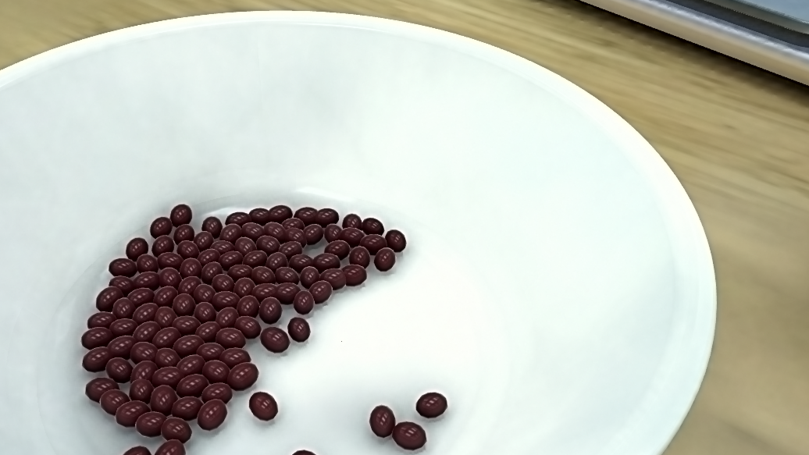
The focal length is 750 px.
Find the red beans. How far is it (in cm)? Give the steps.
Position in the image: (247, 295)
Endpoints: (200, 278), (276, 286)
Span in pixels = sqrt((276 - 200)^2 + (286 - 278)^2) = 76 px
Actual span ≈ 1.9 cm
Depth = focal length * actual span / span in pixels = 750 * 1.9 / 76 = 18.8 cm
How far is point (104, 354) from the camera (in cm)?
15.9
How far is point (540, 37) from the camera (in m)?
0.301
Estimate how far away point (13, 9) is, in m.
0.311
